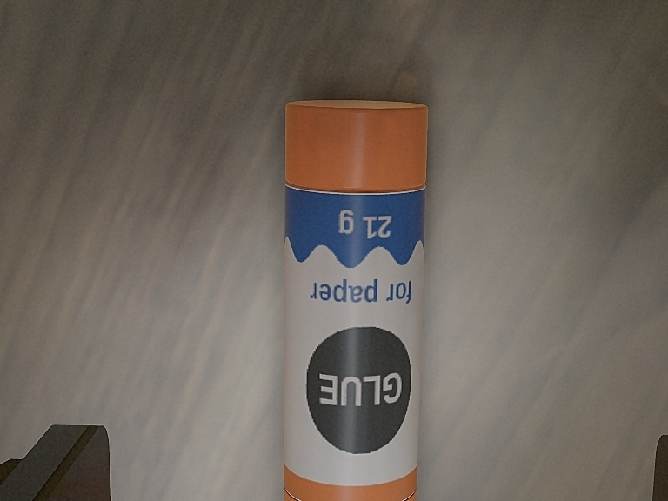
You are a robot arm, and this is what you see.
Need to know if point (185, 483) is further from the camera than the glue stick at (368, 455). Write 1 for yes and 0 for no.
1
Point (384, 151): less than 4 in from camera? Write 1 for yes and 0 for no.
0
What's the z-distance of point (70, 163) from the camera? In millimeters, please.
225 mm
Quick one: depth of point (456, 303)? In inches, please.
9.0 in
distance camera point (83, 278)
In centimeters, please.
23.0 cm
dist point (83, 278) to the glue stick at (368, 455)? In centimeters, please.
7.3 cm
